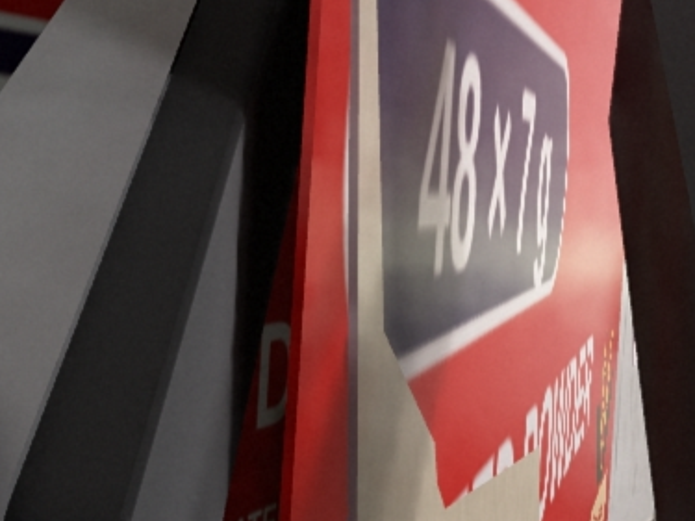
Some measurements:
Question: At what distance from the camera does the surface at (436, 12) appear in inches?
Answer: 3.0

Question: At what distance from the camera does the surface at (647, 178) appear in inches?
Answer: 2.5

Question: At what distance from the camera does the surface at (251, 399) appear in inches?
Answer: 7.6

